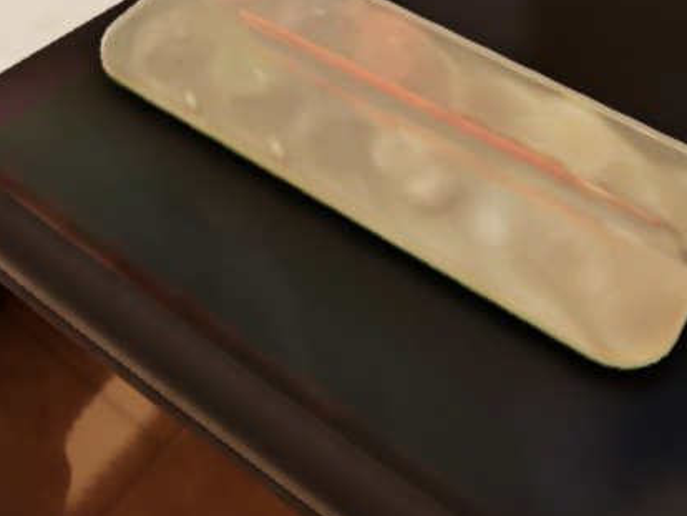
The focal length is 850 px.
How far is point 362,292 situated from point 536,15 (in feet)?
0.413

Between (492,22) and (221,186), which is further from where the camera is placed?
(492,22)

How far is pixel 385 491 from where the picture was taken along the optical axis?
0.696 ft

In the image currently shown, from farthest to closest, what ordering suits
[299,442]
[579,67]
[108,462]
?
[108,462]
[579,67]
[299,442]

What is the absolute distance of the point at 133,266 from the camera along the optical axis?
24.2 cm

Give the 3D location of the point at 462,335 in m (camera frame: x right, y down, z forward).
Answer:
(0.032, 0.021, 0.231)

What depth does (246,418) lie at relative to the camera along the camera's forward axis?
8.82 inches

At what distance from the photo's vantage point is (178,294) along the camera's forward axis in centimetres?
23.8

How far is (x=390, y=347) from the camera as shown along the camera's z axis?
0.754 feet

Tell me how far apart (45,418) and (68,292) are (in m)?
0.810

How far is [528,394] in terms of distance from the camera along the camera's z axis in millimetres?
223

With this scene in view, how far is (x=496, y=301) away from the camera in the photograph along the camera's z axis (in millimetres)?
230

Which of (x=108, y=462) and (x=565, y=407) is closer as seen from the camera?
(x=565, y=407)

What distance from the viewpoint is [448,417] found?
0.723 ft

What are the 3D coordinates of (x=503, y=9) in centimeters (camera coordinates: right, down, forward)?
(5.7, -8.8, 29.3)

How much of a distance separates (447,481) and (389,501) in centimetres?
1.5

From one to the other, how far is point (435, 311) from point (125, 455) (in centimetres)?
80.8
